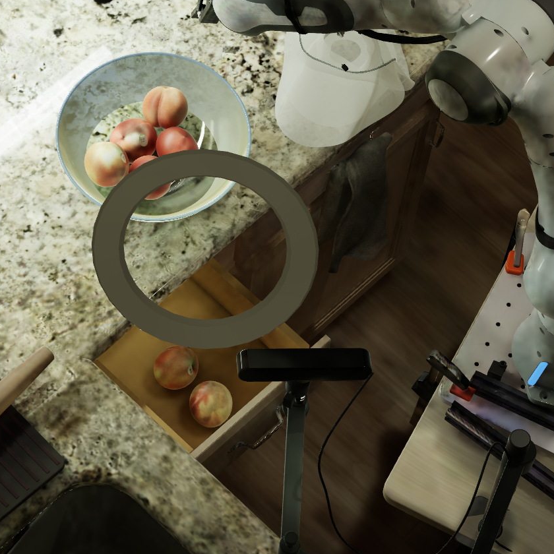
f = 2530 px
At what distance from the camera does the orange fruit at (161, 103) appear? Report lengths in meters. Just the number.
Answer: 3.78
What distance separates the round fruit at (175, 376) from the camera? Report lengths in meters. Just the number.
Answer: 3.79
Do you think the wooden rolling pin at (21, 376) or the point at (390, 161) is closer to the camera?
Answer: wooden rolling pin at (21, 376)
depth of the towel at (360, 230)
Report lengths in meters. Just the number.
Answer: 4.12
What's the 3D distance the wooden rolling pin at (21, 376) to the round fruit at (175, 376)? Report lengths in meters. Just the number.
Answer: 0.29
